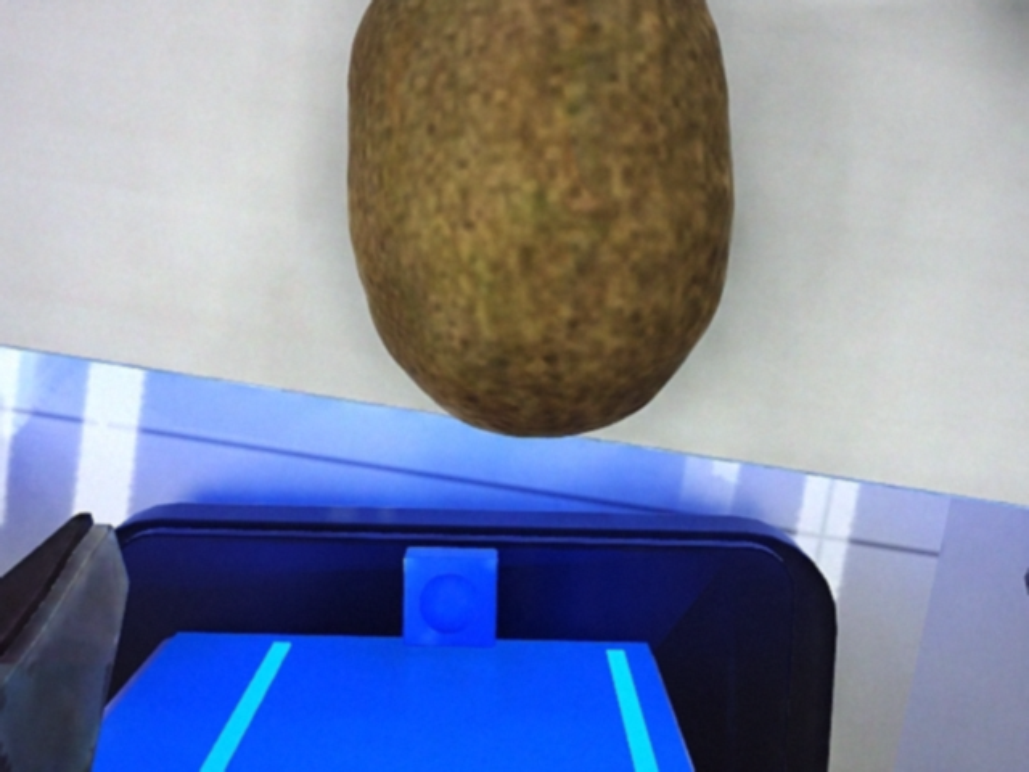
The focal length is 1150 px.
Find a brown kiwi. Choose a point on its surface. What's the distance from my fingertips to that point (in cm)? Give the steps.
Where the fingertips would meet: pixel (541, 536), depth ≈ 9.9 cm
Brown kiwi: pixel (539, 193), depth ≈ 13.2 cm
Ahead = object depth − fingertip depth = 13.2 − 9.9 = 3.3 cm
Right of the fingertips ≈ 0.1 cm
Down from the fingertips ≈ -3.5 cm
Straight-line distance = √(ahead² + right² + down²) = √(3.3² + 0.1² + (-3.5)²) = 4.8 cm
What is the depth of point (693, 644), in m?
0.823
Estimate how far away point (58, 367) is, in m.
0.938
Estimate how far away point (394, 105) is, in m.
0.140
